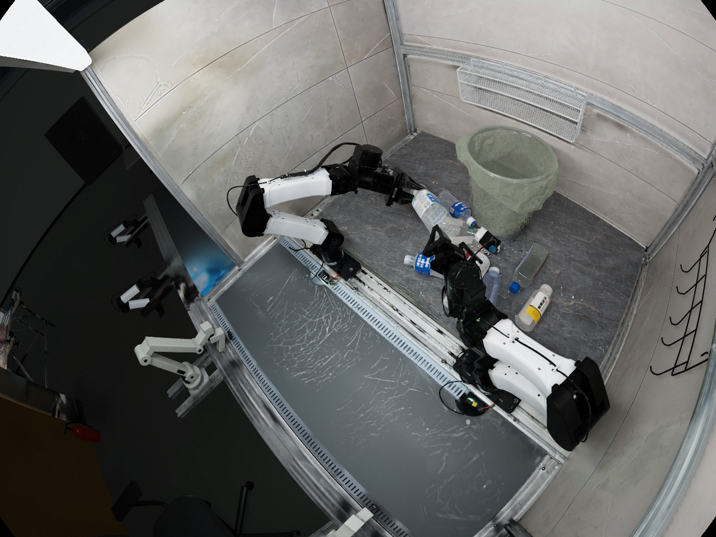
(1) Is the mesh bin at column 472, row 206 less than 220 cm out from the lens? Answer yes or no.
Solution: yes
(2) Could you estimate how far the green bin at column 485, row 156 is from the camera? Round it. Tell me briefly.
Solution: Approximately 86 cm.
(3) What distance is there between the mesh bin at column 472, row 206 and the spot at pixel column 312, row 320? Round it. Tell me briefly.
Solution: ~63 cm
(4) Is the hanging wire basket at column 462, row 98 more remote from the camera than the large clear plastic bottle at column 424, row 198? Answer yes or no.
Solution: yes
(5) Is it the case that the spot at pixel column 312, row 320 lies farther from the camera than the spot at pixel column 371, row 176? Answer yes or no.
Solution: yes
(6) Tell me which of the spot at pixel column 624, row 298 and the spot at pixel column 232, row 301 is more distant from the lens. Tell me briefly.
Solution: Farther: the spot at pixel column 232, row 301
